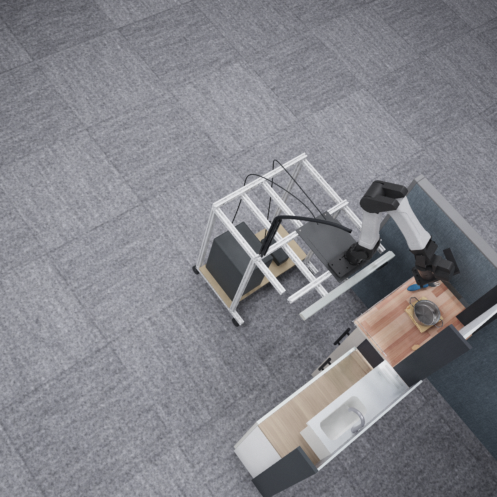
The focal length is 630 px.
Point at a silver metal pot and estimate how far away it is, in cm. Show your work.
Position in the image: (423, 308)
Opposite edges: (413, 315), (439, 308)
Size in the image = sqrt((439 - 413)**2 + (315 - 308)**2) = 27 px
True size ~ 10.0 cm
Distance from the camera = focal length * true size / size in the image = 630 * 10.0 / 27 = 233.3 cm
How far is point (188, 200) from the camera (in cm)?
301.2
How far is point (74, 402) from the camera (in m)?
2.48
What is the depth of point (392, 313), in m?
2.25
